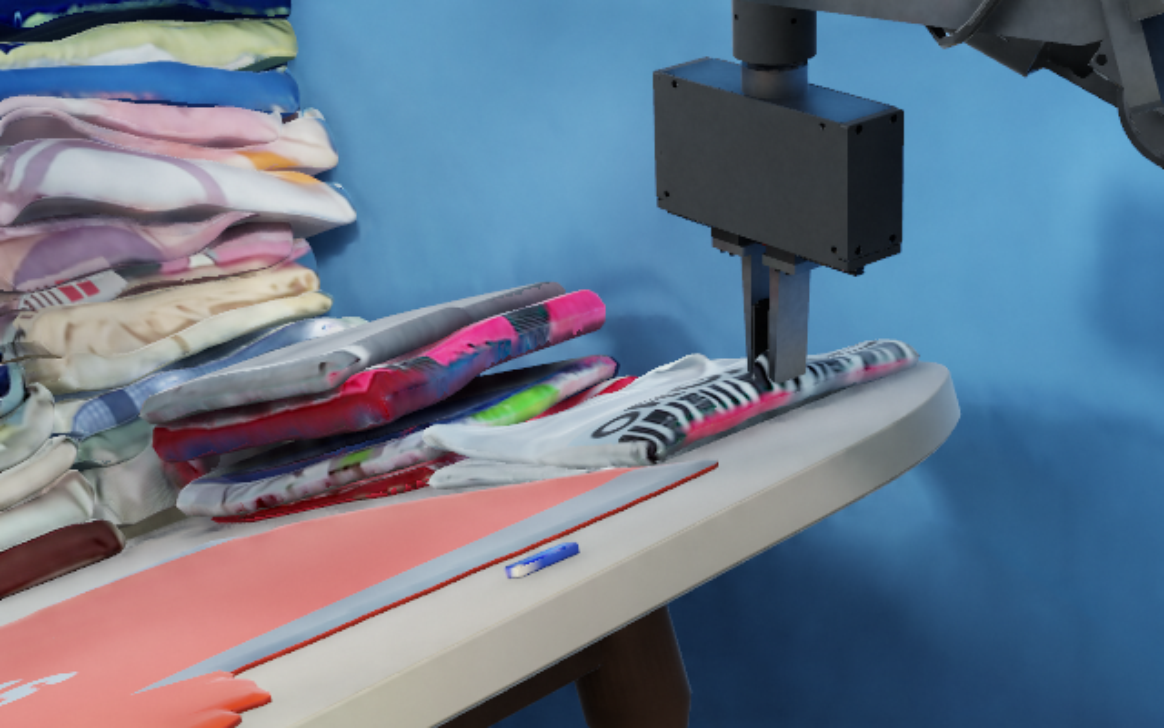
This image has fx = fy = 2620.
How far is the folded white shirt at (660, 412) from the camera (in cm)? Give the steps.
Real span ≈ 30.3 cm
Edge pixels: (431, 476), (908, 344)
Span in the image = √((908 − 431)² + (476 − 344)²) = 495 px
Depth = focal length × real span ÷ span in the image = 2620 × 30.3 ÷ 495 = 160.4 cm
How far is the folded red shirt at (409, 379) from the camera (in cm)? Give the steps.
Real span ≈ 32.0 cm
Edge pixels: (160, 460), (605, 316)
Span in the image = √((605 − 160)² + (460 − 316)²) = 468 px
Depth = focal length × real span ÷ span in the image = 2620 × 32.0 ÷ 468 = 179.1 cm
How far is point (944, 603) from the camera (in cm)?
178.4
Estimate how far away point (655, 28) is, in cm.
181.9
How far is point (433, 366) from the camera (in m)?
1.701
